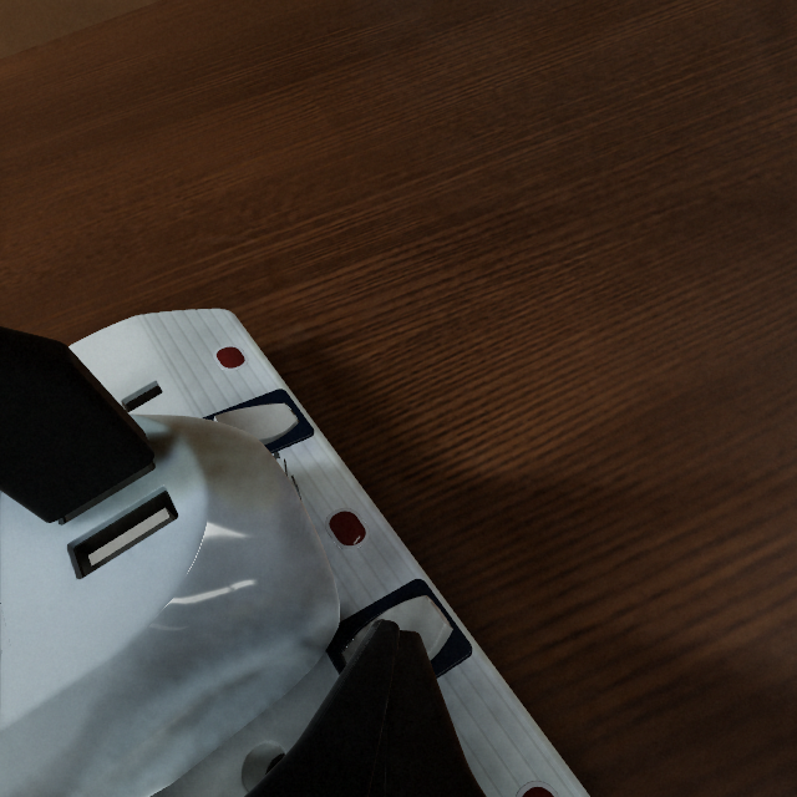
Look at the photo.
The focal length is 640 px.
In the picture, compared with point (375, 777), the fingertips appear higher.
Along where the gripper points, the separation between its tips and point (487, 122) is 7 inches.
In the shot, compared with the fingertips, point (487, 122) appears higher.
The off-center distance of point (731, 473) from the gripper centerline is 3 inches right.
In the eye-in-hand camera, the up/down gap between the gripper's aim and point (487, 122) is 3 inches up.
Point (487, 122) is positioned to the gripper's right.
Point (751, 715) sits 4 inches from the camera.
